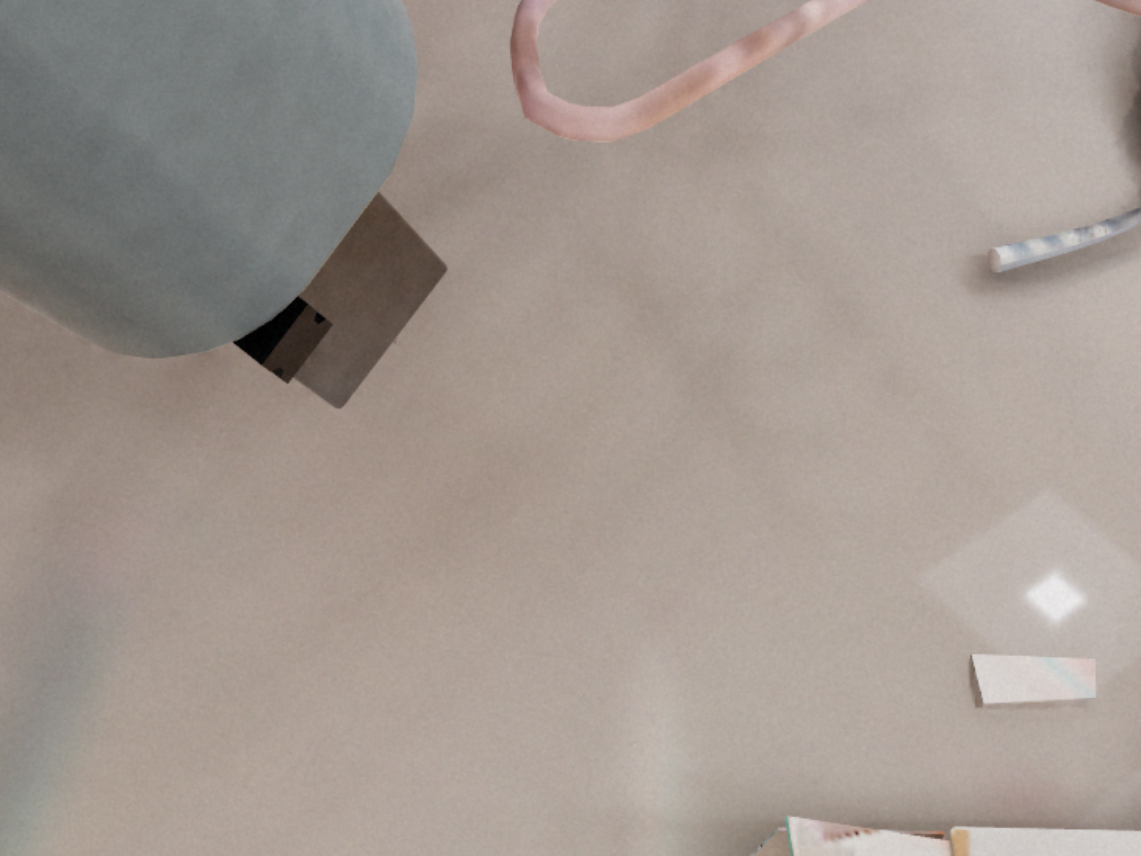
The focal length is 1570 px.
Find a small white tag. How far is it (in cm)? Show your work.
Pixel: (1047, 675)
Edges: (976, 679), (1095, 679)
Apparent size = 1095 - 976 = 119 px
Real size ≈ 2.8 cm
Depth = focal length × real size / apparent size = 1570 × 2.8 / 119 = 36.9 cm
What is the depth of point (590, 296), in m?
0.44
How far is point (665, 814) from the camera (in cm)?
34.6
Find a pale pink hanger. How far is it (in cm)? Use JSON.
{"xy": [531, 82], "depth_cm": 27.6}
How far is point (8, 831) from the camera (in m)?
0.34
